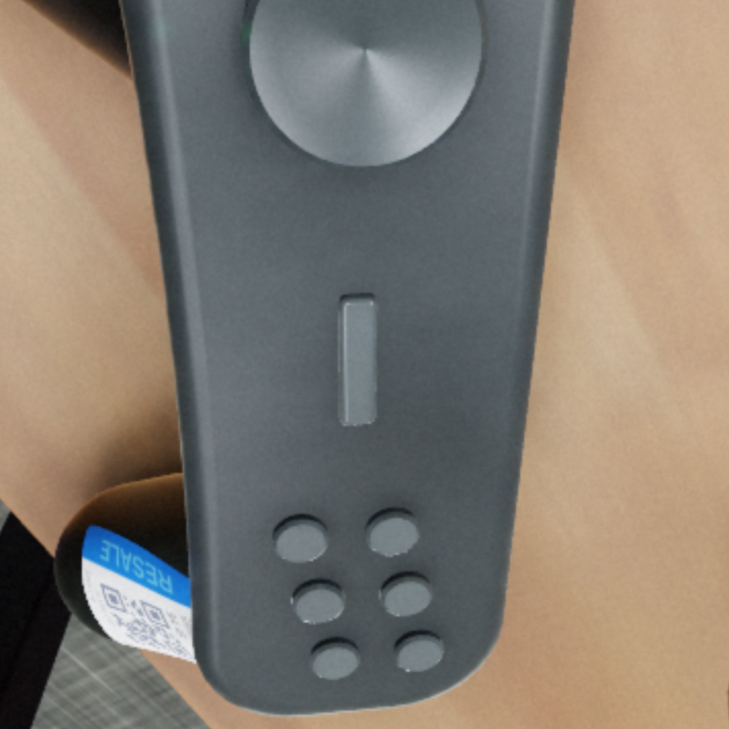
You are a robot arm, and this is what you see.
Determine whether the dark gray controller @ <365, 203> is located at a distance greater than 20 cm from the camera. no
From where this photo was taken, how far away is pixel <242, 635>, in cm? 15.5 cm
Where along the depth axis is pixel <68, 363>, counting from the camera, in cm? 18.5 cm
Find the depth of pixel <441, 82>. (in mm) 113 mm
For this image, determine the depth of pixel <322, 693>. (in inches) 6.5 in
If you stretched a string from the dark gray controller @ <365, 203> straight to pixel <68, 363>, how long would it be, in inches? 3.4 in
